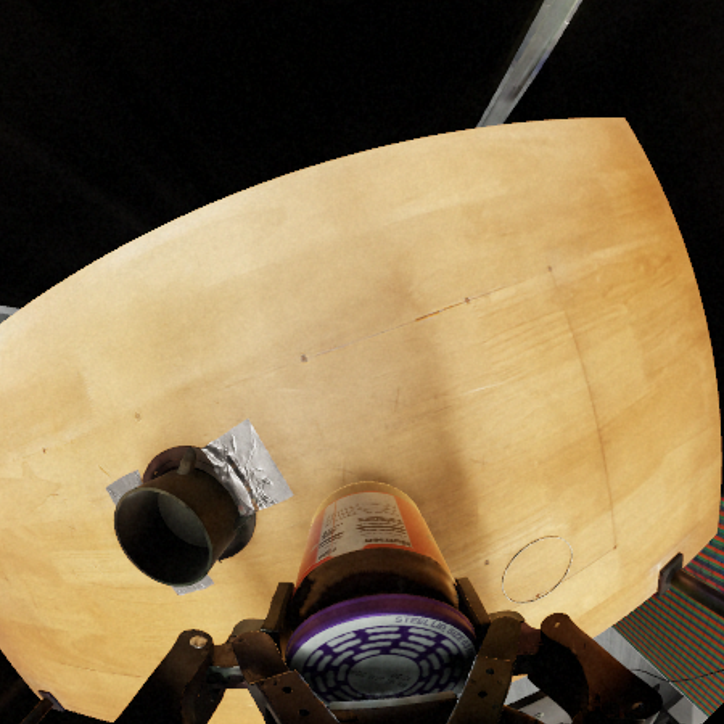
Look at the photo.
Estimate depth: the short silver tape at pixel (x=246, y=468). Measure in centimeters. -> approx. 26.2 cm
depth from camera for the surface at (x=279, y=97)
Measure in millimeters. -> approx. 444 mm
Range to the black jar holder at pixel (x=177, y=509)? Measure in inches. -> approx. 10.1 in
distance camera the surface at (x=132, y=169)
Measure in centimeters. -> approx. 40.9 cm
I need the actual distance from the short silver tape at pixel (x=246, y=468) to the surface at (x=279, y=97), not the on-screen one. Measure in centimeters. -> approx. 53.7 cm
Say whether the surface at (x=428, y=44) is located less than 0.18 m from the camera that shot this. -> no
